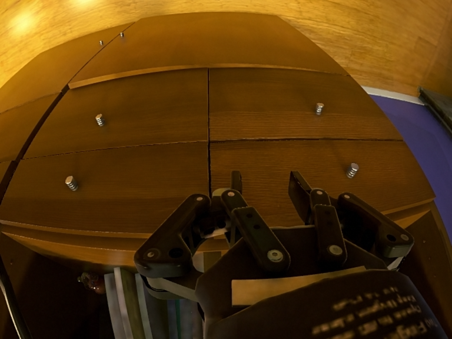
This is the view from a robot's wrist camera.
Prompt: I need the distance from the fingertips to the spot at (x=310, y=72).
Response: approximately 363 mm

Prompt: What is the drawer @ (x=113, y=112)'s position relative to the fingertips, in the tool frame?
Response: left: 223 mm, up: 47 mm and forward: 167 mm

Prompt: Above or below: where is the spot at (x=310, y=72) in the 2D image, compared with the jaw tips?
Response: above

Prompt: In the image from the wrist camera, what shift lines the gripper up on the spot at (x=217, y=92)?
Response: left: 48 mm and up: 68 mm

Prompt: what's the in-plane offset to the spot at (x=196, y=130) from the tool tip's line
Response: left: 73 mm and up: 18 mm

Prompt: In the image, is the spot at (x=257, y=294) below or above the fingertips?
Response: below

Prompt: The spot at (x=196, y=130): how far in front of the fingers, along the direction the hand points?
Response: approximately 121 mm

